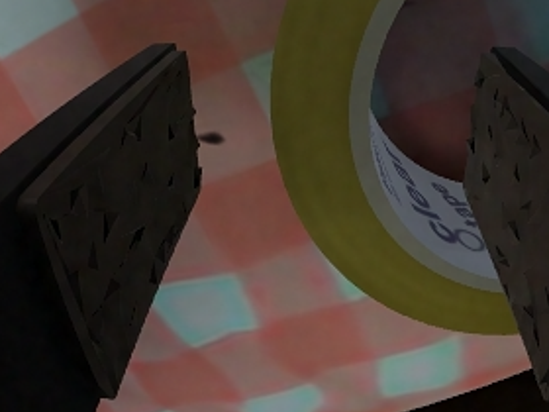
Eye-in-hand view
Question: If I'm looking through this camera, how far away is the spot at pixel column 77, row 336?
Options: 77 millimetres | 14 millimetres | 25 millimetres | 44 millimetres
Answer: 44 millimetres

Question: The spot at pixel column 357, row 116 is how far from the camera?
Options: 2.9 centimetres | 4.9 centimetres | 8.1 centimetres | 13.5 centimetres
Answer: 8.1 centimetres

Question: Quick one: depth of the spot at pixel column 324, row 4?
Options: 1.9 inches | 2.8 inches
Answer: 2.8 inches

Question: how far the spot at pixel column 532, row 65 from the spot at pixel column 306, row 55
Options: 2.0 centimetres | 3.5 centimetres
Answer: 3.5 centimetres

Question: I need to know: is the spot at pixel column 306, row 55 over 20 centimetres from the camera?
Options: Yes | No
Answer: No

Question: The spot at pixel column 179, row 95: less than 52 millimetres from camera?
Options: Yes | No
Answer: No

